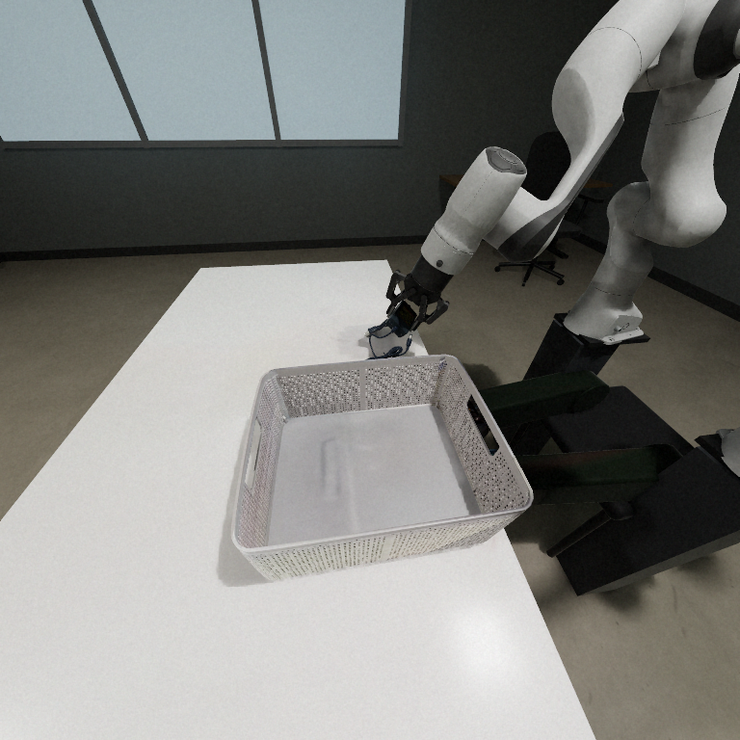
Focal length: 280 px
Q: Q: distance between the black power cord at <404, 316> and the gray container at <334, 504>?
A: 41.0 cm
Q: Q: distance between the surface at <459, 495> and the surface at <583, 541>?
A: 79.8 cm
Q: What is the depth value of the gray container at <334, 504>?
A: 44.8 cm
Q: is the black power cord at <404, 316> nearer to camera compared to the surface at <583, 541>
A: yep
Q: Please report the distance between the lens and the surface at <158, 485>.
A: 47.4 cm
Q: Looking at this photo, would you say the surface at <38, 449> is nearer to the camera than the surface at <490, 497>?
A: nope
